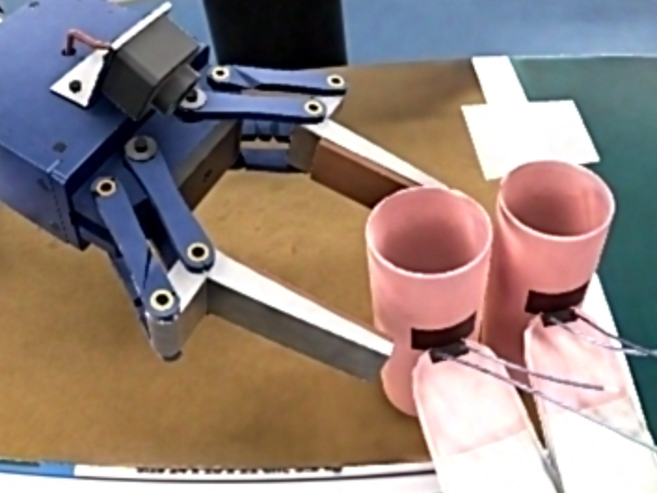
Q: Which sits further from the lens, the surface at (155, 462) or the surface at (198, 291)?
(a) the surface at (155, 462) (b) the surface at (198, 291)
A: (a) the surface at (155, 462)
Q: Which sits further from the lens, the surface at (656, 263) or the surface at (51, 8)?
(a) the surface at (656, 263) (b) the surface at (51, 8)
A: (a) the surface at (656, 263)
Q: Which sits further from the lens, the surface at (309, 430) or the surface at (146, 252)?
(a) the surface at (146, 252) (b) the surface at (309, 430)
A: (b) the surface at (309, 430)
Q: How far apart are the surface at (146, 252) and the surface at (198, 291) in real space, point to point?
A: 1.9 cm
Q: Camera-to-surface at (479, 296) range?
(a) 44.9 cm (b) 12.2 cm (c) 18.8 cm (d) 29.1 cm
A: (c) 18.8 cm
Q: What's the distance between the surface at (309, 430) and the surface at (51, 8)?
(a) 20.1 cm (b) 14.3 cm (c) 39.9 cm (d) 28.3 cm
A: (a) 20.1 cm
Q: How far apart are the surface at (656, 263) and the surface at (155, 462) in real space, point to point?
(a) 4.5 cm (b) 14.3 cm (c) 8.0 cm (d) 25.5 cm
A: (d) 25.5 cm
